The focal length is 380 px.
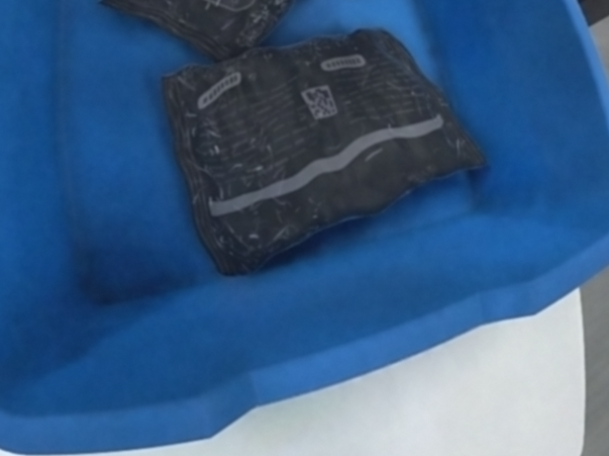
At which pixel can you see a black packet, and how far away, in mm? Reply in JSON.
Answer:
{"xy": [299, 145], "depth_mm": 133}

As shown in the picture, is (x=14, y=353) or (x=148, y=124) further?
(x=148, y=124)

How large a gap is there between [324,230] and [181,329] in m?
0.076

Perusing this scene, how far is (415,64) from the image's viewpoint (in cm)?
16.5

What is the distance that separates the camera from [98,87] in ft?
0.461

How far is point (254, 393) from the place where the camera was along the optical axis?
8.6 centimetres

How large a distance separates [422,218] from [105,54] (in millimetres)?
163

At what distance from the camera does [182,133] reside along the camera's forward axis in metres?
0.129

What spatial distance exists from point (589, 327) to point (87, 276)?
5.284ft

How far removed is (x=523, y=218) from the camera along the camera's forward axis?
14.3 centimetres

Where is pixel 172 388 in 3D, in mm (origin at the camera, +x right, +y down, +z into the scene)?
(-30, 36, 77)

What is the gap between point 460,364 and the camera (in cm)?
17.6

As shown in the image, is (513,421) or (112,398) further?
(513,421)

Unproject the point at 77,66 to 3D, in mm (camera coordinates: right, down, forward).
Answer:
(-102, -70, 138)

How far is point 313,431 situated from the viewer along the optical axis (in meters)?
0.158

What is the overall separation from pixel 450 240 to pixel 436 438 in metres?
0.112

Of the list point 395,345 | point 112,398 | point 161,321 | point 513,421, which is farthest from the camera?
point 513,421

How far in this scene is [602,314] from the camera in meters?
1.175
